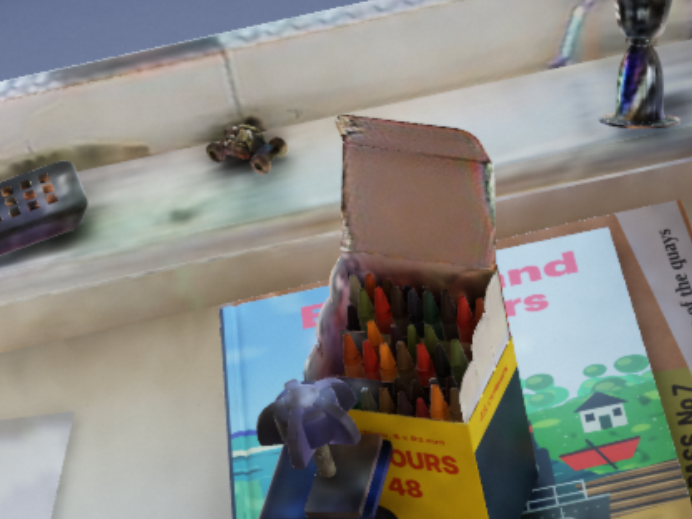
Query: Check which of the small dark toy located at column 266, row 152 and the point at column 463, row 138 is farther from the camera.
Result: The small dark toy located at column 266, row 152 is deeper.
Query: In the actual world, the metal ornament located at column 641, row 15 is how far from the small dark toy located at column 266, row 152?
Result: Best guess: 21.7 cm.
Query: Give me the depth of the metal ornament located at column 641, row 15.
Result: Looks like 119.2 cm.
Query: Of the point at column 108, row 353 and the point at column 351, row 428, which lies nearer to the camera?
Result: The point at column 351, row 428 is in front.
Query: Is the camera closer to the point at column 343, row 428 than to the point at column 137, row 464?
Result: yep
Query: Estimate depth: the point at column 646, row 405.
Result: Somewhere near 107.6 cm.
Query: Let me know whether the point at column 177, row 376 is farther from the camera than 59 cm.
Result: yep
